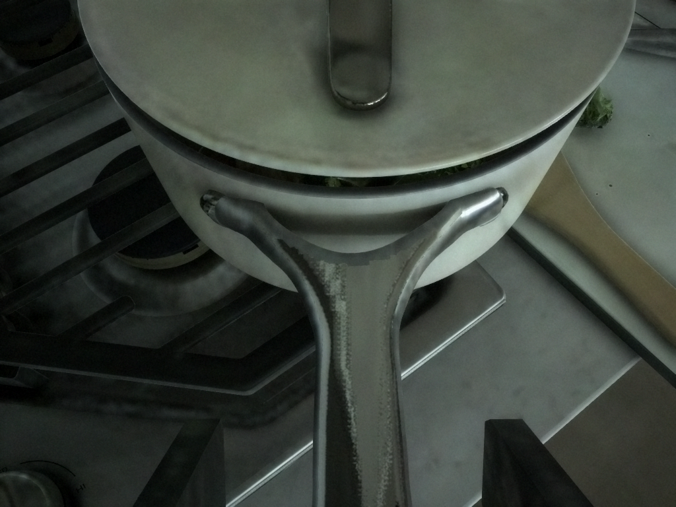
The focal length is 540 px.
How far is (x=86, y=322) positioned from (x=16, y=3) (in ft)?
0.819

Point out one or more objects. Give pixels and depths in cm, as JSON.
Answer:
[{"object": "white saucepan", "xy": [406, 238], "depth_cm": 16.4}, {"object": "hob grate", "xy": [221, 373], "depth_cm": 25.2}]

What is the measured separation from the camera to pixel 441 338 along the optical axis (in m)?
0.300

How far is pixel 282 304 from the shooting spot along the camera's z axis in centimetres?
33.6

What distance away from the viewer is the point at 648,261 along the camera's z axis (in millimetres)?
317

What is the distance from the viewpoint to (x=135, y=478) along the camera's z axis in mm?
266

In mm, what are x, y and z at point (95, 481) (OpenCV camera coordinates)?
(-120, 113, 265)

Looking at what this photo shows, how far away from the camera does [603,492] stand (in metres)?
1.126

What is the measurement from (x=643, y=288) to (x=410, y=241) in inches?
8.06

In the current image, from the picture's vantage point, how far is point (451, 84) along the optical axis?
16.6 cm

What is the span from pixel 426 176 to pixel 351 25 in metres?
0.127

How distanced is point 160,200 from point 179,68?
170mm

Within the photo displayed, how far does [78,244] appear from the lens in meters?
0.354

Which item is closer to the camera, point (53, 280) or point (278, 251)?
point (278, 251)

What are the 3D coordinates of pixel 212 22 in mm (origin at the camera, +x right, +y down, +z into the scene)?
(-42, -77, 179)

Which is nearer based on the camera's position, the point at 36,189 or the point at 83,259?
the point at 83,259

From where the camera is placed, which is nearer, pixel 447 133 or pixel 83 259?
pixel 447 133

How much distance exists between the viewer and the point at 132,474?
0.267 metres
